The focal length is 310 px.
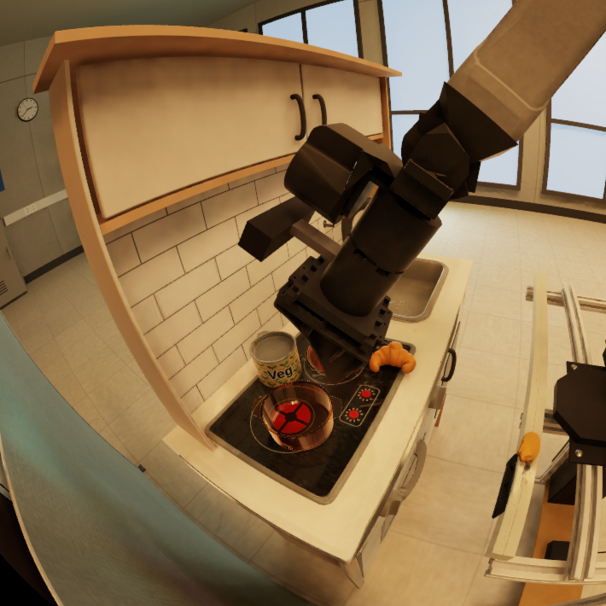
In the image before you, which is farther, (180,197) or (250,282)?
(250,282)

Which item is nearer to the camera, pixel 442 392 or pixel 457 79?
pixel 457 79

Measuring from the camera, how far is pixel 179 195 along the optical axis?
0.261 meters

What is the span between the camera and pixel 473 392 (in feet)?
3.599

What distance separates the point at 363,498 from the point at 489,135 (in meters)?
0.342

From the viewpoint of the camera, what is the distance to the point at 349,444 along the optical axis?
340 millimetres

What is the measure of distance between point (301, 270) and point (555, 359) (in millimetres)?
1438

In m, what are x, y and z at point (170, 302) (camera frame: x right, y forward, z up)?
(-0.160, 0.352, -0.003)

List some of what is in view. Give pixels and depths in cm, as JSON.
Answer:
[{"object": "cupboard", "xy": [222, 101], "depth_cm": 26.1}, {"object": "bread", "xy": [392, 351], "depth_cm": 42.3}, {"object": "clear cooking pot", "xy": [287, 422], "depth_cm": 37.8}]

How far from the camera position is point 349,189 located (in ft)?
0.685

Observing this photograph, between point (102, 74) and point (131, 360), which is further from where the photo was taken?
point (131, 360)

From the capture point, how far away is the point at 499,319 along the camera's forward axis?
1406 mm

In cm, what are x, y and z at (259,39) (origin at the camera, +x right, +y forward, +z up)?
(-5.0, 21.6, 24.5)

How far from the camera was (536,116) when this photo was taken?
116 millimetres

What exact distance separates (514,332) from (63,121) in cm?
171.4

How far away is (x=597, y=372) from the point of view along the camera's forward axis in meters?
0.228

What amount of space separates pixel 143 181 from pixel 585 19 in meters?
0.340

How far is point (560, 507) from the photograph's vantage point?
54.3 centimetres
